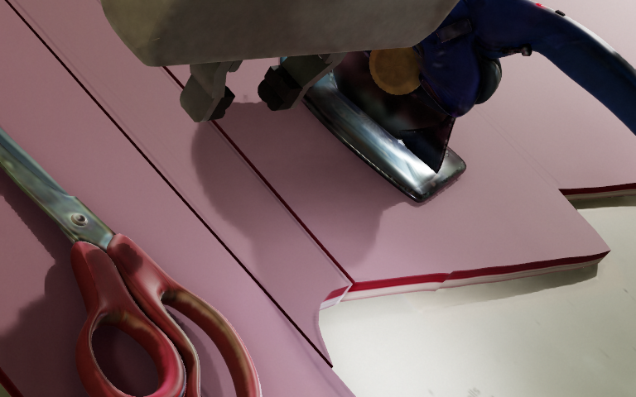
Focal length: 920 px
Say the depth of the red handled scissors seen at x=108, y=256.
approx. 16.8 inches
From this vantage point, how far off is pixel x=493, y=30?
approx. 23.4 inches
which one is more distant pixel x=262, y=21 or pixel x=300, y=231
pixel x=300, y=231
